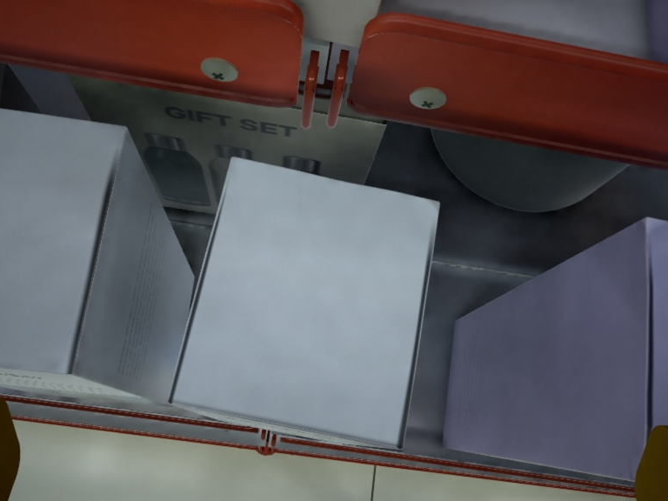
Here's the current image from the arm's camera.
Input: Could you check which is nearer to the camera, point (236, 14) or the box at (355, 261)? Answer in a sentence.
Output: It's point (236, 14).
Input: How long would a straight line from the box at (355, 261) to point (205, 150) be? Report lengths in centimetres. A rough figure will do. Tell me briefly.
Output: Roughly 18cm in a straight line.
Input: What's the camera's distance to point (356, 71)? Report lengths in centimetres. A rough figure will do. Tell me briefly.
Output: Estimated at 19cm.
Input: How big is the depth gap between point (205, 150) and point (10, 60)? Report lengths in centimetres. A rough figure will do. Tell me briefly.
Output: 20cm behind.
